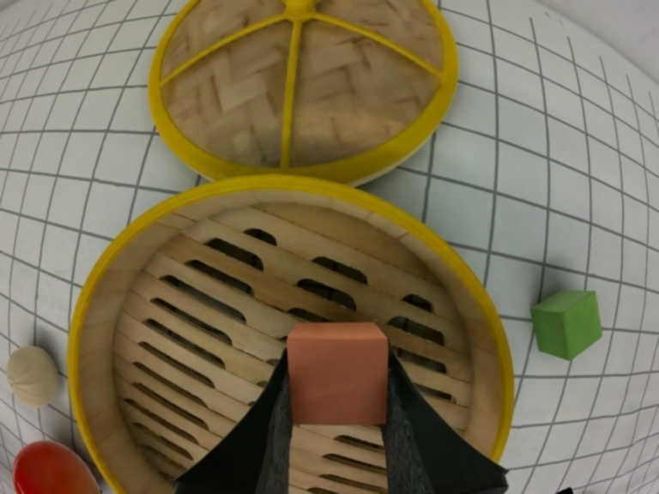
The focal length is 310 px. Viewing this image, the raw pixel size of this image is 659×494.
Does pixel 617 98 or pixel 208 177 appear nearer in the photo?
pixel 208 177

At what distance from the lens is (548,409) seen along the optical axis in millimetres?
173

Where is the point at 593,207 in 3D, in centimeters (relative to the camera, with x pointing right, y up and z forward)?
(20.8, 3.1, 18.4)

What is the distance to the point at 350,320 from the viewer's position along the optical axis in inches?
5.93

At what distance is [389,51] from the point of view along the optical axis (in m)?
0.163

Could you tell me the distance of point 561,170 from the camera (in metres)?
0.186

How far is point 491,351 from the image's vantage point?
12.5 centimetres

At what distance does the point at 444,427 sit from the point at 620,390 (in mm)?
256

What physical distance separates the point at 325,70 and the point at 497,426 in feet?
0.678

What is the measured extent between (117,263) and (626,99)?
0.447 m

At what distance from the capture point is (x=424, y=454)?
0.215 ft

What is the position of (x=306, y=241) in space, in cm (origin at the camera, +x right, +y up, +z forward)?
(-1.1, 0.3, 15.3)

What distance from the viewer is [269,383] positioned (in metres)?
0.097

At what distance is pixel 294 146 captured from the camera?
6.42 inches

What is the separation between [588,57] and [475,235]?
0.820ft

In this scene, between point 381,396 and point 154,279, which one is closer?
point 381,396

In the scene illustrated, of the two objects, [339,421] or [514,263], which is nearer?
[339,421]
